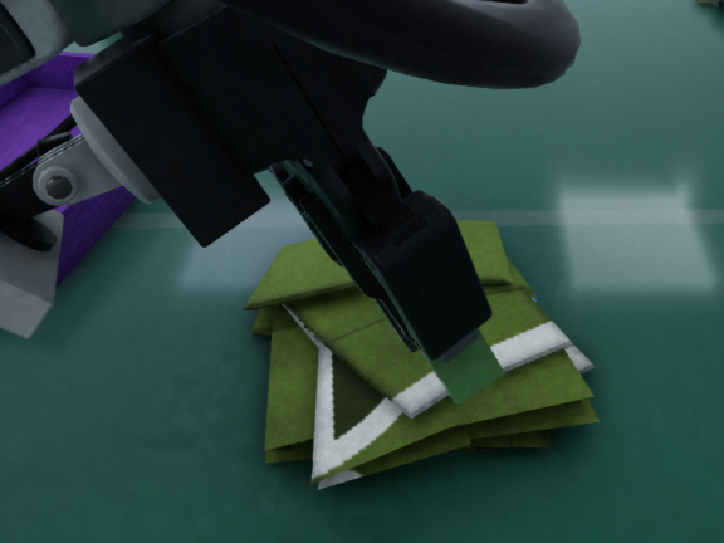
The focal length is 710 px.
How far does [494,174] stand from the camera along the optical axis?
1.752ft

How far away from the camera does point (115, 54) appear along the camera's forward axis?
210 millimetres

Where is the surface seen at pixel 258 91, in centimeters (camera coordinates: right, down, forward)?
(-2.9, -5.2, 20.5)

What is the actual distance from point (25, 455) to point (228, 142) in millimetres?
251

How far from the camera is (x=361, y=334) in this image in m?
0.369

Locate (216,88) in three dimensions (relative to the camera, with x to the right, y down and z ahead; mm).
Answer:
(-41, -52, 205)

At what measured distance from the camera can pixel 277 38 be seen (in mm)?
200

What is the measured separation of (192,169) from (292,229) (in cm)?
28.7

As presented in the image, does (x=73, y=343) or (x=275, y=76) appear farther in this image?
(x=73, y=343)

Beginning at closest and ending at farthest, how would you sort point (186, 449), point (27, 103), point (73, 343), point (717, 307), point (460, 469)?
point (460, 469) → point (186, 449) → point (717, 307) → point (73, 343) → point (27, 103)

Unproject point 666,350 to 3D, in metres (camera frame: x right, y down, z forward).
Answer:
(0.172, 0.044, 0.389)

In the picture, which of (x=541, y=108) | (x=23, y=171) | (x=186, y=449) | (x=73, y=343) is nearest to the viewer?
(x=23, y=171)

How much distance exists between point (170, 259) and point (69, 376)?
0.106 m

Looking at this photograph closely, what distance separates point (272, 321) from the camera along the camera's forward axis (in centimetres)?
43.0

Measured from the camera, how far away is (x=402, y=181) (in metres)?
0.247

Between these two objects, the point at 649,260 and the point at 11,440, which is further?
the point at 649,260

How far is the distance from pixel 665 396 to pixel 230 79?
11.15 inches

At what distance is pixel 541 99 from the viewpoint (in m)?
0.613

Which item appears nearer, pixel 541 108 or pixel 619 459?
pixel 619 459

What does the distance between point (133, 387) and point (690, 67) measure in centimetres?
54.9

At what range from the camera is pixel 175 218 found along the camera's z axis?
0.528 metres

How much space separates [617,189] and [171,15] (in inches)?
15.33

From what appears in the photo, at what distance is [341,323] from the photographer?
0.382m
